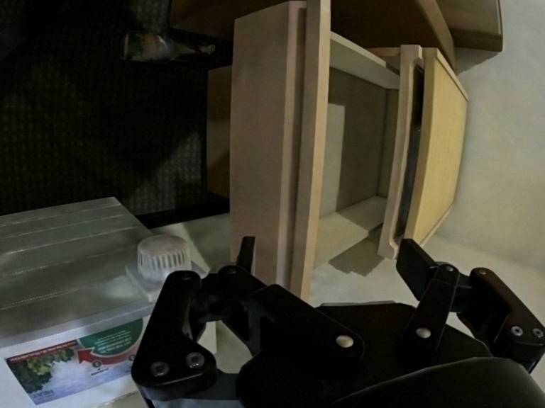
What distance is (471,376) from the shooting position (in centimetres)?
3.1

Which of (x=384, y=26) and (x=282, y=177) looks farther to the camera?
(x=384, y=26)

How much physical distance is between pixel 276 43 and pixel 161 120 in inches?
24.54

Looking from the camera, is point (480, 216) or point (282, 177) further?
point (480, 216)

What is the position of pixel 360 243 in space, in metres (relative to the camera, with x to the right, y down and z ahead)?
(0.180, 0.080, 0.541)

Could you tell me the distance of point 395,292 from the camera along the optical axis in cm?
53.5

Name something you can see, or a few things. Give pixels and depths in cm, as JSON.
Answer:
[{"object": "bottle", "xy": [158, 44], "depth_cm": 66.1}, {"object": "thermostat knob", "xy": [162, 262], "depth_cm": 27.1}, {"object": "drawer", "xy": [413, 95], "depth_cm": 42.4}]

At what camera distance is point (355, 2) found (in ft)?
1.374

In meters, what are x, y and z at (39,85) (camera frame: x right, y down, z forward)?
(-0.614, -0.313, 0.498)

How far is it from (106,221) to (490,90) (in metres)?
1.130

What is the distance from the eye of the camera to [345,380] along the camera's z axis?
6.0 centimetres

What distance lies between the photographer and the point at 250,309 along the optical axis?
0.300 ft

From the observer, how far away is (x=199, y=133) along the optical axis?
90.8 cm

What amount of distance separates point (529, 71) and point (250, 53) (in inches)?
36.24

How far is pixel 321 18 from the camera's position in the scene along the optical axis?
242mm

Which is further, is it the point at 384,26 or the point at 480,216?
the point at 480,216

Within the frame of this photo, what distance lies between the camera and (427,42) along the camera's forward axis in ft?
1.754

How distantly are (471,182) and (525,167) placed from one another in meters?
0.208
